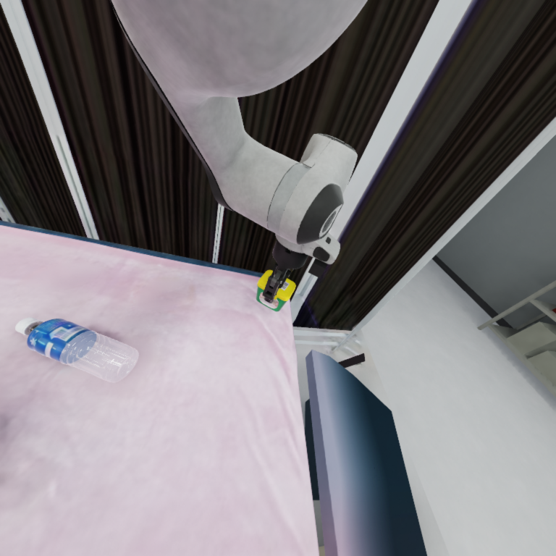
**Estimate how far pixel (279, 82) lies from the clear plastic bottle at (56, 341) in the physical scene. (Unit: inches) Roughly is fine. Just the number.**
20

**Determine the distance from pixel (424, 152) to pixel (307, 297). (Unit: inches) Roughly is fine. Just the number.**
27

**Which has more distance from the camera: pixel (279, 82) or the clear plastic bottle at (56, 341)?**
clear plastic bottle at (56, 341)

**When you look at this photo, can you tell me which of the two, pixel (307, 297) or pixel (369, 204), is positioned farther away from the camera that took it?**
pixel (307, 297)

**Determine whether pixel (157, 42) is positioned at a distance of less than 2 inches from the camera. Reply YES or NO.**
NO.

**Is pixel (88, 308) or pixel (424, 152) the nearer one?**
pixel (88, 308)

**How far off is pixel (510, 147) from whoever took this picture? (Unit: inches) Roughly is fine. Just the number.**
24

